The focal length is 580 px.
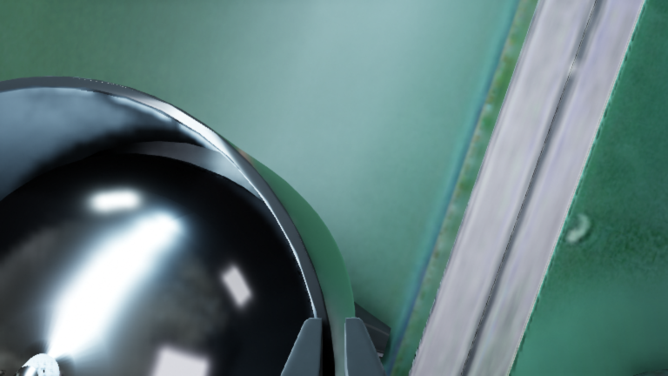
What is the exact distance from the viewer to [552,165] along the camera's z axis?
283 mm

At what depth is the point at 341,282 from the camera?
162 mm

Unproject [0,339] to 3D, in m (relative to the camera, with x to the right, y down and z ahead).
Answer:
(-0.074, 0.034, 0.130)

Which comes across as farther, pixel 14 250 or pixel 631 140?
pixel 631 140

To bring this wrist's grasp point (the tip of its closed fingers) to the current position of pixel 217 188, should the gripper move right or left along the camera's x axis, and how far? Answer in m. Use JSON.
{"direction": "left", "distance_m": 0.031}

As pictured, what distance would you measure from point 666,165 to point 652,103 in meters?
0.031

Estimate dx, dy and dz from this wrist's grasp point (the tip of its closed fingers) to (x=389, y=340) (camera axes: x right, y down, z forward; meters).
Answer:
(0.028, 0.048, 0.181)

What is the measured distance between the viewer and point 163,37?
32.0 centimetres

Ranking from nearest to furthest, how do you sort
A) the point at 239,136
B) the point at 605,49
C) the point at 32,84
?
1. the point at 32,84
2. the point at 605,49
3. the point at 239,136

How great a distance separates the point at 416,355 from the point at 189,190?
0.183 metres

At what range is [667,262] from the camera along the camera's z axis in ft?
0.921

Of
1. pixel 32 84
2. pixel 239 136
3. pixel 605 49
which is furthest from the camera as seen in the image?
pixel 239 136

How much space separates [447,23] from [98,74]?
19.2cm

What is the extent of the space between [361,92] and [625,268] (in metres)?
0.156

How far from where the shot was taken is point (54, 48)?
32.9 cm

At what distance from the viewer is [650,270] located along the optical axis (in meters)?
0.282

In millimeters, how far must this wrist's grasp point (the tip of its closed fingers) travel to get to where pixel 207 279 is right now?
36

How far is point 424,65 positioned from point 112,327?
21.7 cm

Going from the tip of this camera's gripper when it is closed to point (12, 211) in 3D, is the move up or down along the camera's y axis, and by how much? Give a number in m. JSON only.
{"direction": "up", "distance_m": 0.024}

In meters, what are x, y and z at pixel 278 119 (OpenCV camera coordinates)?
(-0.029, -0.036, 0.310)

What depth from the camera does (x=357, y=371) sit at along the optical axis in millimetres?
95

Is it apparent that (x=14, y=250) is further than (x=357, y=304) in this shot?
No

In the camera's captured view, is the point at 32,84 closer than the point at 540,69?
Yes

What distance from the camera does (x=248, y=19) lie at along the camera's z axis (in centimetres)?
31.3

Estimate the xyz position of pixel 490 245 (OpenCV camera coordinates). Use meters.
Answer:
(0.077, 0.028, 0.287)

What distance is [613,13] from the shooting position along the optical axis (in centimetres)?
28.0

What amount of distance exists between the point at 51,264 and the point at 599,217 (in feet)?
0.810
